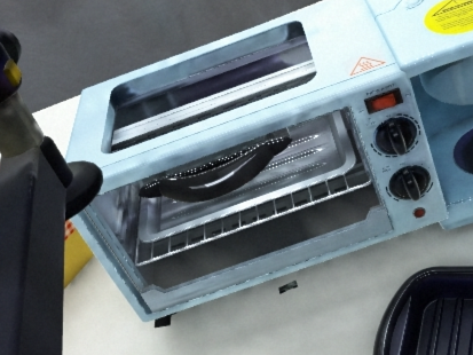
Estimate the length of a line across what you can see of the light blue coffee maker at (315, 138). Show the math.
Physical size: about 24.3 cm
Opposite edges: (272, 20), (356, 249)
Size in the image = sqrt((356 - 272)^2 + (249 - 20)^2) = 244 px
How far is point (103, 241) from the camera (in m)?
0.645
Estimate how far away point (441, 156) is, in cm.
73.6
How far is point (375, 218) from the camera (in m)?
0.664
